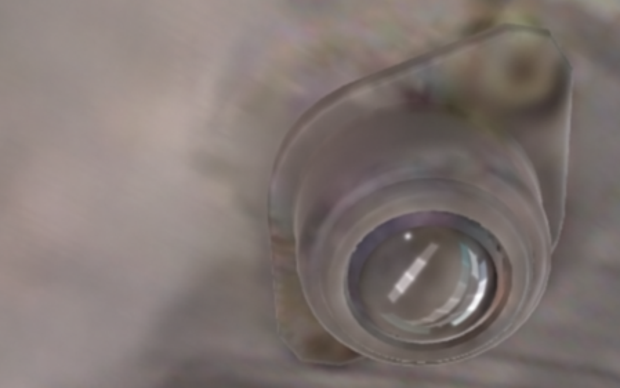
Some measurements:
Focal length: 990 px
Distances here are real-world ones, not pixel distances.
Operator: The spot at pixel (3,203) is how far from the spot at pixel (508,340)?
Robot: That's roughly 5.9 centimetres.
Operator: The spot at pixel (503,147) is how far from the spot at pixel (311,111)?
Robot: That's roughly 2.0 centimetres.
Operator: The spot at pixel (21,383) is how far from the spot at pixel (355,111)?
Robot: That's roughly 5.4 centimetres.
